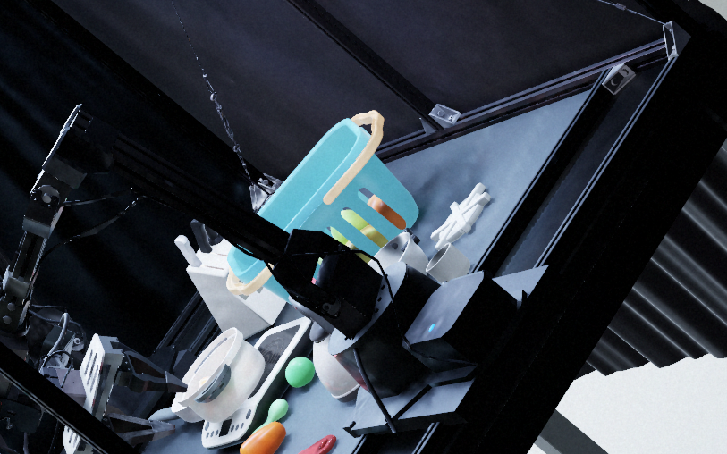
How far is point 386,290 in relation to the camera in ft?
8.483

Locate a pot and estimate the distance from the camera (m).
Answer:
(227, 374), 2.991 m

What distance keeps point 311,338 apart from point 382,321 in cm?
27.7

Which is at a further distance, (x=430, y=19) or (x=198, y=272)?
(x=198, y=272)

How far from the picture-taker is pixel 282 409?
2.956m

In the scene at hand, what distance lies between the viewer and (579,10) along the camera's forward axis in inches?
109.79

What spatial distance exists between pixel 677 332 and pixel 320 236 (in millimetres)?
944

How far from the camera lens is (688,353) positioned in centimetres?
343.9

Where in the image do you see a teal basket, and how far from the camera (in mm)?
[333, 159], 3167 mm

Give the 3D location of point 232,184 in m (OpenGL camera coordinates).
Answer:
(-0.197, 0.064, -3.732)

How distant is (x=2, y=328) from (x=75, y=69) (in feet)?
3.449

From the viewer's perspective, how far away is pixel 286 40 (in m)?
3.298

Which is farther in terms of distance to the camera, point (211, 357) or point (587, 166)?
point (211, 357)

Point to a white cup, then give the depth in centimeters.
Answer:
[446,267], 276.7 centimeters

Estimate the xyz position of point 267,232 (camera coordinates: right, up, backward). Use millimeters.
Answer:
(-99, -6, -2570)

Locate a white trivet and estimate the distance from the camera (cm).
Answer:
[467, 210], 290.2 cm

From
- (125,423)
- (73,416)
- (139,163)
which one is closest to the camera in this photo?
(73,416)

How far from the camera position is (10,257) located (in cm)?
361.8

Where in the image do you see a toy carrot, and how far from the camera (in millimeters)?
[255,448], 2887 millimeters

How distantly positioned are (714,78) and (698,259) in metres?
0.528

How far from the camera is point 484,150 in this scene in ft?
10.005

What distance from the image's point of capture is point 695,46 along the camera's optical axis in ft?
8.716
